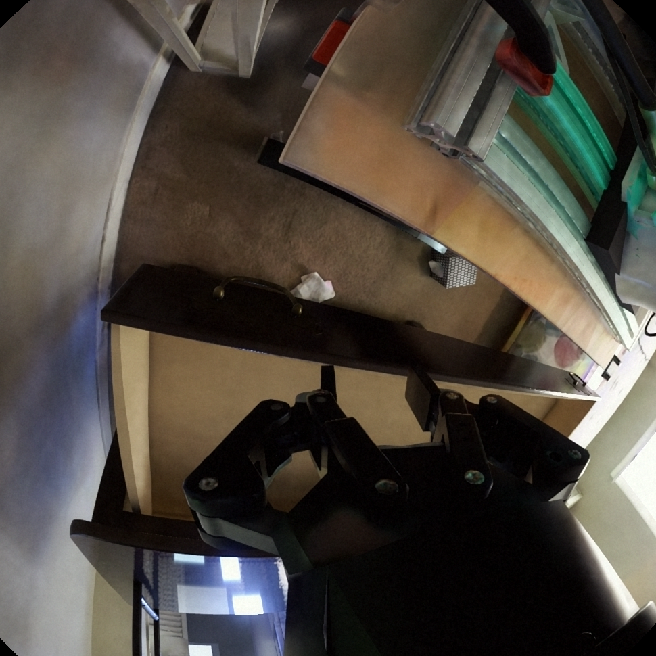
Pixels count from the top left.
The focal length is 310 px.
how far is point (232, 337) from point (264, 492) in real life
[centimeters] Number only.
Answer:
11.8
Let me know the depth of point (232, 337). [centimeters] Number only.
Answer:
17.8
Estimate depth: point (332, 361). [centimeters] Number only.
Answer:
20.6
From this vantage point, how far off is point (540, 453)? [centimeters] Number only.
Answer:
8.2
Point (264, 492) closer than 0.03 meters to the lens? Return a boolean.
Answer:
false
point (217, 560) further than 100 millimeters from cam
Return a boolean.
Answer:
true
